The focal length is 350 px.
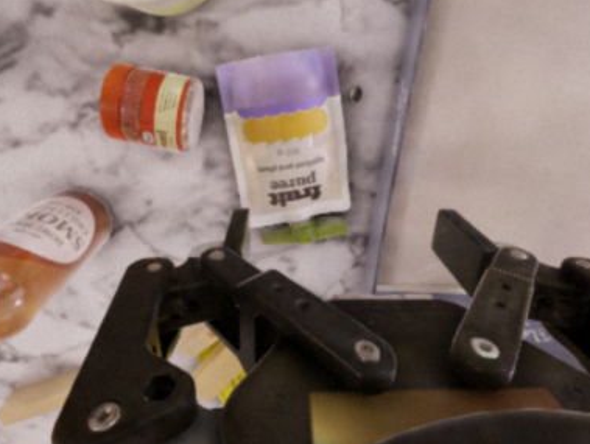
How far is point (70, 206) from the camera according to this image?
0.716 ft

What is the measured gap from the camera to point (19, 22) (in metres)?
0.196

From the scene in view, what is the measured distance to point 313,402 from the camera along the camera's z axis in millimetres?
71

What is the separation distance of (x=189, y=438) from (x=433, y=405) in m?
0.048

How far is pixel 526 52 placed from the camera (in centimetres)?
22.1

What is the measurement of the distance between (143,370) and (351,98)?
205 mm

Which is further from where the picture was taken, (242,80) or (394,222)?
(394,222)

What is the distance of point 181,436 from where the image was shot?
71mm

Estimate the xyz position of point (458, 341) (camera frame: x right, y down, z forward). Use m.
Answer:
(0.035, 0.025, 0.077)

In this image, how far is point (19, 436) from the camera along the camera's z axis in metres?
0.341

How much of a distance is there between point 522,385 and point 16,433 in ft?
1.441

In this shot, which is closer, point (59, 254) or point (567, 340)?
point (567, 340)

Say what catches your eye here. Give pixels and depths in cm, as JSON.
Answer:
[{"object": "wooden block", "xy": [16, 412], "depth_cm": 29.2}, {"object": "small jar", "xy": [164, 95], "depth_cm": 18.0}, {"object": "packet", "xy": [277, 131], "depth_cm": 20.6}, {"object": "sauce bottle", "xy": [73, 228], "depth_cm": 20.8}]

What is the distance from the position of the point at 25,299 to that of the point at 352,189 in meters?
0.204

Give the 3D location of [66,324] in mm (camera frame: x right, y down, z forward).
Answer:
(-190, 84, 291)

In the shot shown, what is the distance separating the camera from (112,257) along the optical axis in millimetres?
268

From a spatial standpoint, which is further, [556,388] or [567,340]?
[567,340]

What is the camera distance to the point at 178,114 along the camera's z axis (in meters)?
0.182
